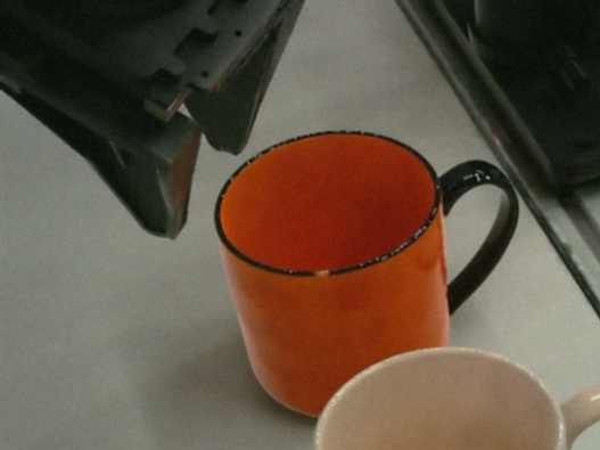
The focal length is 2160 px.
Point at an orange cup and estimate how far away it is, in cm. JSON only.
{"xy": [321, 253], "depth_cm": 92.3}
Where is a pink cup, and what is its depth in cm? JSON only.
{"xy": [502, 442], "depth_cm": 80.5}
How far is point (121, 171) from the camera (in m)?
0.737
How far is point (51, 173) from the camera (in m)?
1.020
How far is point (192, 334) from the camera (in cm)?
93.2
